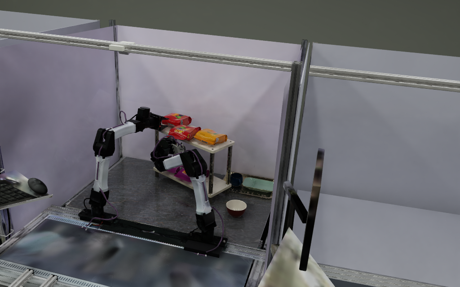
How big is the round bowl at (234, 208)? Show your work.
Real size ≈ 10.6 cm
Edges: (226, 208), (246, 208)
Size in pixels = 246 - 226 = 20 px
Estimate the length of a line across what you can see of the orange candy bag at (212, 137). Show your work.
Real size ≈ 16.7 cm
Edges: (196, 132), (224, 142)
Size in pixels = sqrt((224 - 196)^2 + (142 - 132)^2) = 30 px
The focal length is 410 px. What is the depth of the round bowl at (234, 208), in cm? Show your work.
Depth = focal length * real size / size in pixels = 410 * 10.6 / 20 = 217.3 cm
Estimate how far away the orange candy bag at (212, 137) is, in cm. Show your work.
Depth = focal length * real size / size in pixels = 410 * 16.7 / 30 = 228.2 cm
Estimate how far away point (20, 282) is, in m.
1.716
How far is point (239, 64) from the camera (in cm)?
143.9
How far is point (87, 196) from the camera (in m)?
2.425
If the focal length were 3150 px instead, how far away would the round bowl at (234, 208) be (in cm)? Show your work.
Depth = focal length * real size / size in pixels = 3150 * 10.6 / 20 = 1669.5 cm
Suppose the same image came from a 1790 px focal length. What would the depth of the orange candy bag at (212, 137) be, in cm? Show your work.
Depth = focal length * real size / size in pixels = 1790 * 16.7 / 30 = 996.4 cm
